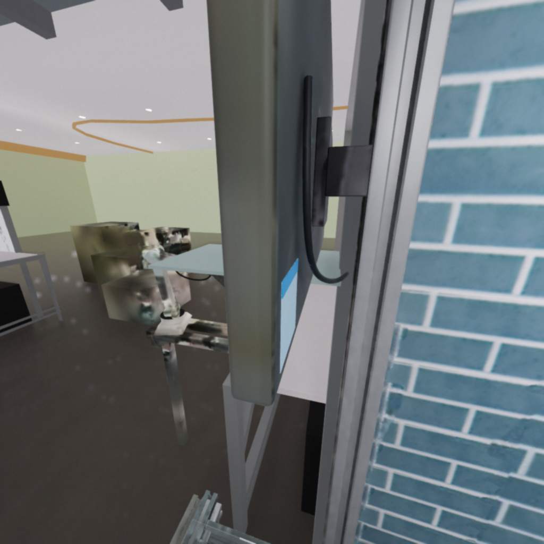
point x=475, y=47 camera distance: 15.9 centimeters.
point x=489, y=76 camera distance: 16.2 centimeters.
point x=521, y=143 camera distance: 16.8 centimeters.
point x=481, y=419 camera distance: 24.0 centimeters.
